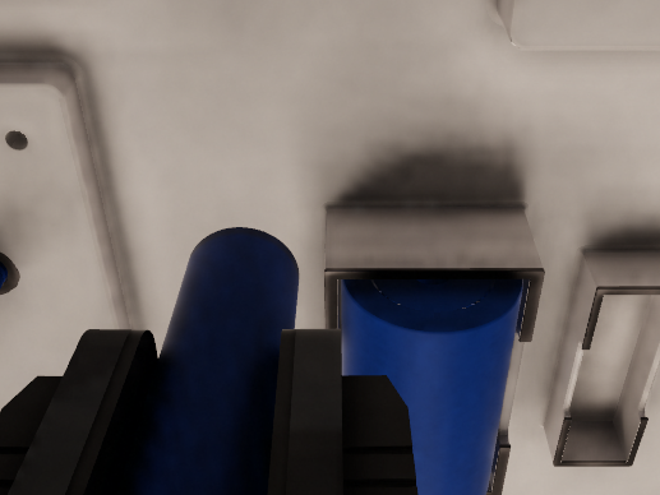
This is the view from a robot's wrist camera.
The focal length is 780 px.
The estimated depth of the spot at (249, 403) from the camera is 0.082 m.
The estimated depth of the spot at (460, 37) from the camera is 0.133 m.
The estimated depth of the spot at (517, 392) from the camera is 0.185 m.
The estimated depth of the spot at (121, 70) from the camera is 0.138 m.
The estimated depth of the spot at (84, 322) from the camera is 0.163 m.
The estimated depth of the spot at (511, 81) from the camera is 0.138 m.
